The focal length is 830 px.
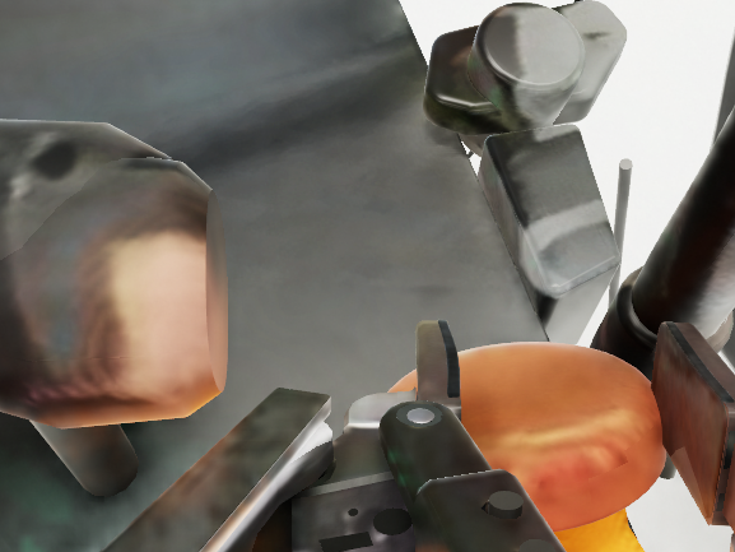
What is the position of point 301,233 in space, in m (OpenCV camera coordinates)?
(-0.019, -0.012, 0.241)

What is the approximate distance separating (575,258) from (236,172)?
4.08 inches

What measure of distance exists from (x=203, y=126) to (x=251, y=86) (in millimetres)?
23

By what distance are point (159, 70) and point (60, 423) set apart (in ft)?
0.553

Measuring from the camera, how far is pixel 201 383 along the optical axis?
0.437ft

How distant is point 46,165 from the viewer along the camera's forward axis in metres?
0.136

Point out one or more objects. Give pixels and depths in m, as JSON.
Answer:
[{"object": "dark grey cylinder", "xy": [17, 281], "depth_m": 0.127}]

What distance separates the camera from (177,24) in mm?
288

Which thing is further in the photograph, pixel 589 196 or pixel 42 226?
pixel 589 196

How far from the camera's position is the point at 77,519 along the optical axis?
195 millimetres

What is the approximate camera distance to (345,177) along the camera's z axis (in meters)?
0.253

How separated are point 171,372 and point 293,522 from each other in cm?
3.0

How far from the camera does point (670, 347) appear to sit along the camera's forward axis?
157 millimetres

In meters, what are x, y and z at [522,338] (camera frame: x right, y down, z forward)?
(0.042, 0.017, 0.224)

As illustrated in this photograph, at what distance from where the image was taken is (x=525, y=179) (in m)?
0.237

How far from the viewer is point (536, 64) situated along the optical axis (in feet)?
0.784

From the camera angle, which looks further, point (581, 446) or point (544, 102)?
point (544, 102)

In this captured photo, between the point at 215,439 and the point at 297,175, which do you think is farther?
the point at 297,175
